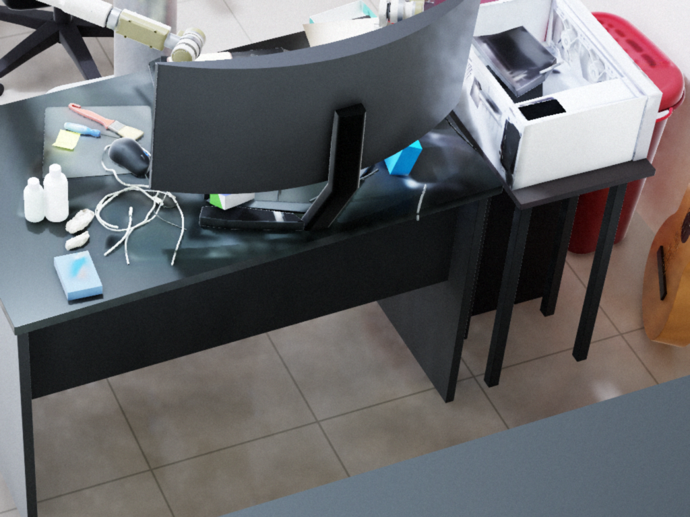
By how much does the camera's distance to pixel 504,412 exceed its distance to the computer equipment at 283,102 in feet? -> 3.2 ft
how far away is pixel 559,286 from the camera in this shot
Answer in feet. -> 17.1 ft
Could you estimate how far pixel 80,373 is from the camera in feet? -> 14.5 ft
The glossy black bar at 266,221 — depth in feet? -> 14.1 ft
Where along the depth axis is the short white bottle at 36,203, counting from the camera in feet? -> 13.9 ft
